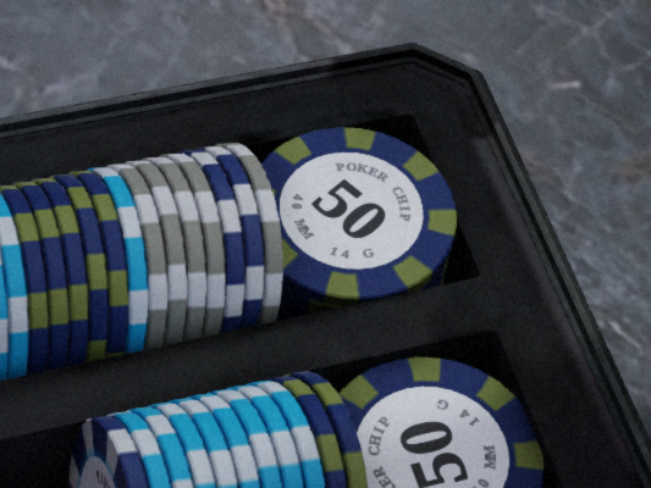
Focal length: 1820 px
Q1. Out of the blue white poker chip at (171, 444) and the poker chips at (359, 229), which one is the farther away?
A1. the poker chips

Q2. Please compute the straight-line distance between the poker chips at (359, 229) and the blue green poker chip at (75, 194). A rough figure will do.
A2. 5 centimetres

Q3. Depth to the blue green poker chip at (75, 194), please. A rough figure will do.
A3. 32 centimetres

Q4. Would you say point (175, 111) sits under 75 centimetres away from the camera?
A4. yes

Q5. Checking: how far is point (494, 0) from my camera right now? A rough figure will do.
A5. 44 centimetres

